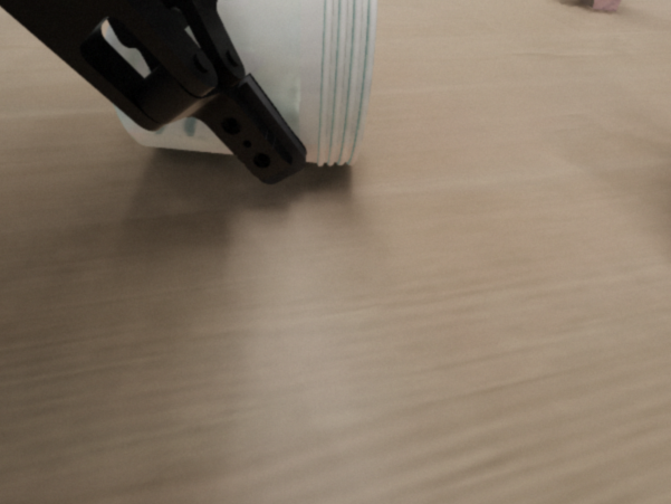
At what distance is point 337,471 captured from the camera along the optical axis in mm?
82

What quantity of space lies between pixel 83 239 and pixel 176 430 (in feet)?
0.27

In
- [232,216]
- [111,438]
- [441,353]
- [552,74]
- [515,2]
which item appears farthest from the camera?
[515,2]

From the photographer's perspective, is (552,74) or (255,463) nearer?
(255,463)

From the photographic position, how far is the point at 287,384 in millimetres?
94

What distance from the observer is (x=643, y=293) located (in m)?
0.13

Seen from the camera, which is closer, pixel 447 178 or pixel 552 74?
pixel 447 178

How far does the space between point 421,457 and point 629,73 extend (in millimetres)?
333

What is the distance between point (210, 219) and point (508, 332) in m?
0.12

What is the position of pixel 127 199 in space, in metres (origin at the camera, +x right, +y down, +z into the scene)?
(-0.089, -0.022, 0.133)

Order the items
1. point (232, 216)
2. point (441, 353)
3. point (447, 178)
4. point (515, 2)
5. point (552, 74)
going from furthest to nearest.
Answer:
point (515, 2) → point (552, 74) → point (447, 178) → point (232, 216) → point (441, 353)

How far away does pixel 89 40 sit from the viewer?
0.248 feet

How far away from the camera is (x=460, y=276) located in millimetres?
126

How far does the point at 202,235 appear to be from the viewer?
0.12m

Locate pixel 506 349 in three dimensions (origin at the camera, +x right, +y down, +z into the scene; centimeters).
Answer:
(5.3, 3.1, 10.9)

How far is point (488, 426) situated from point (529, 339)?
3.4 centimetres

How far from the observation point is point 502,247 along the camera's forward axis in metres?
0.14

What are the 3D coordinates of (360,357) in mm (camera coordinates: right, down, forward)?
(7, 32, 101)

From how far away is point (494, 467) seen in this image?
0.09 metres

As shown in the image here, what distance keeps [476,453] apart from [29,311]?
0.454 ft

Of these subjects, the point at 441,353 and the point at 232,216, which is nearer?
the point at 441,353

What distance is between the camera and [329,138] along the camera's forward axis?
12.6 centimetres

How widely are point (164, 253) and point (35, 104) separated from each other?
0.474ft
